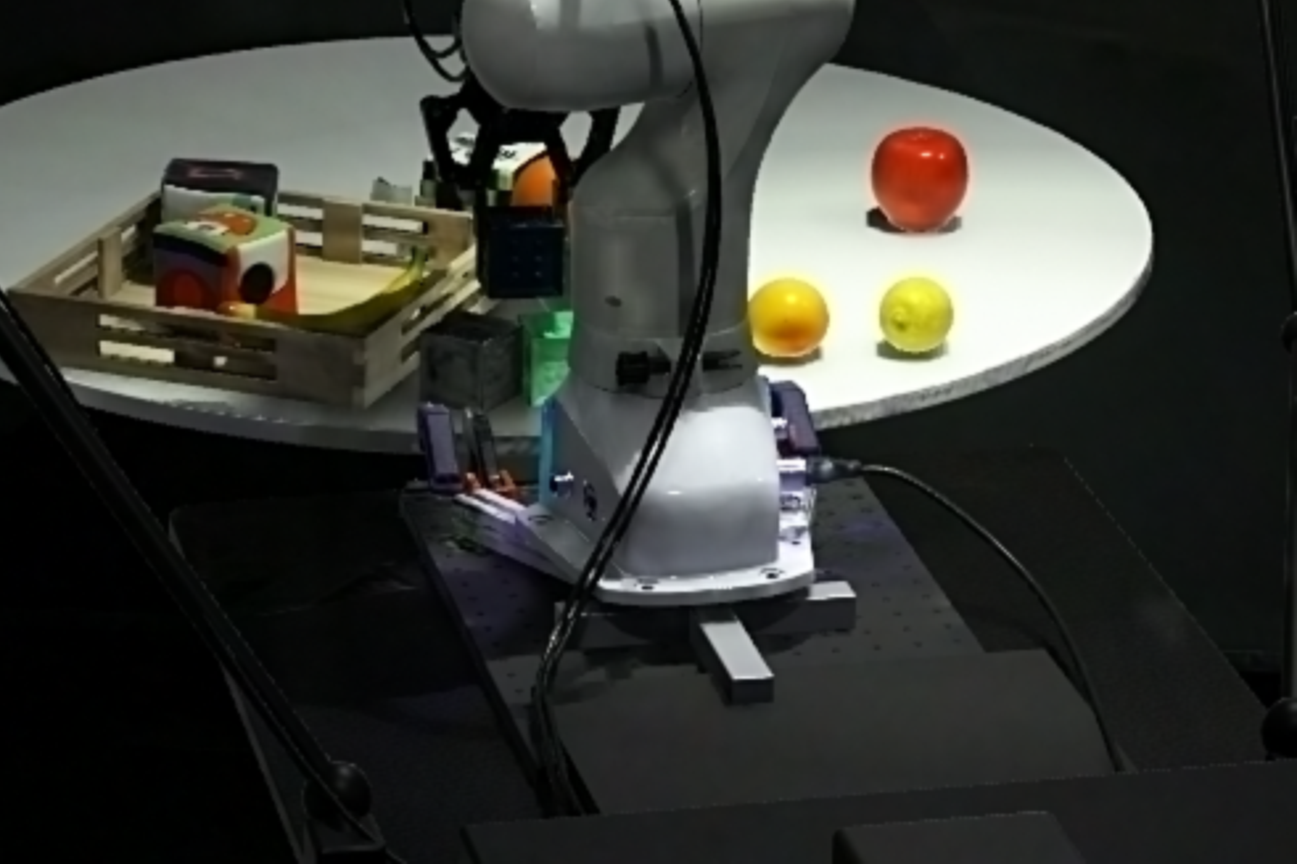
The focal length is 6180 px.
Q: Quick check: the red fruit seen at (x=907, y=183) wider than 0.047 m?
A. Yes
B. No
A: A
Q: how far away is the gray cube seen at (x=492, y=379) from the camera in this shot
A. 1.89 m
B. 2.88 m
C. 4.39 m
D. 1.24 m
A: C
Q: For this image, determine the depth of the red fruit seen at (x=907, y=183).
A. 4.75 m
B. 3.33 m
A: A
